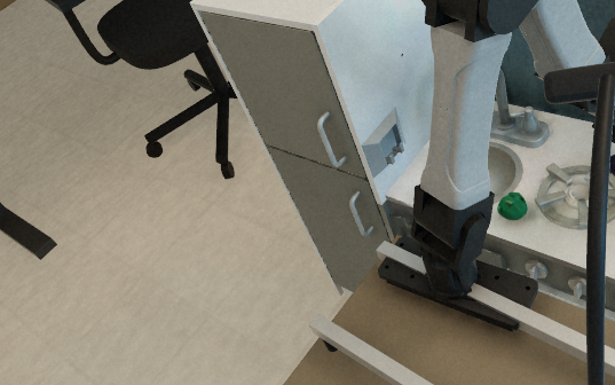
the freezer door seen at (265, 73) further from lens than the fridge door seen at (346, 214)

No

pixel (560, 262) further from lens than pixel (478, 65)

Yes

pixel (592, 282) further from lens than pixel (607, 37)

No

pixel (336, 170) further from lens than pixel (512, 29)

Yes

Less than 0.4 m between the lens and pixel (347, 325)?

No

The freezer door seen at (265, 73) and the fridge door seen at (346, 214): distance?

That's roughly 0.348 m.

